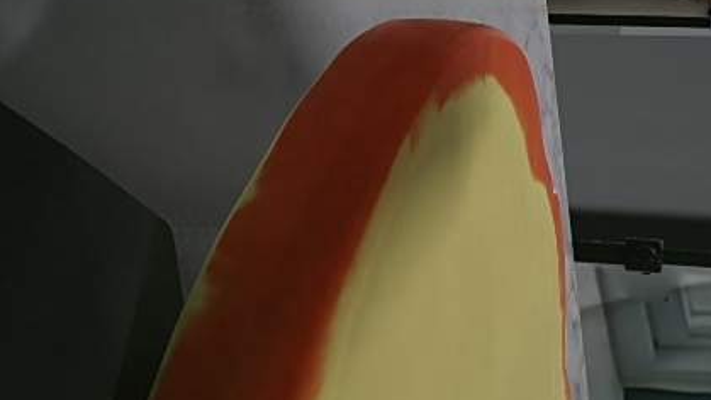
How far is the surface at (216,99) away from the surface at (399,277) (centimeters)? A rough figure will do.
5 centimeters
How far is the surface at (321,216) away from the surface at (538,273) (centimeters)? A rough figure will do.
6 centimeters
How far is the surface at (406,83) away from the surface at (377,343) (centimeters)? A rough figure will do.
2 centimeters
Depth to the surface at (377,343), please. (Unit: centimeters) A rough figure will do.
7 centimeters
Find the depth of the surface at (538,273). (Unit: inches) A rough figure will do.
5 inches
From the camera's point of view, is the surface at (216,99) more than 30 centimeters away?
no
